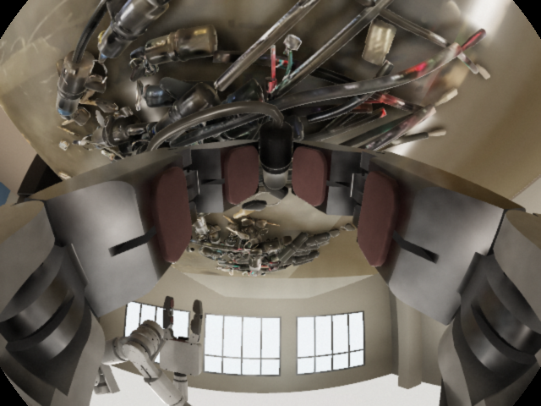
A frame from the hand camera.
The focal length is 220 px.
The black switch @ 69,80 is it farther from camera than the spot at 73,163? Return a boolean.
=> False
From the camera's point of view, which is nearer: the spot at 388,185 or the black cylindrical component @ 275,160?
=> The spot at 388,185.
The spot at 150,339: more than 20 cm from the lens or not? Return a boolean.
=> True
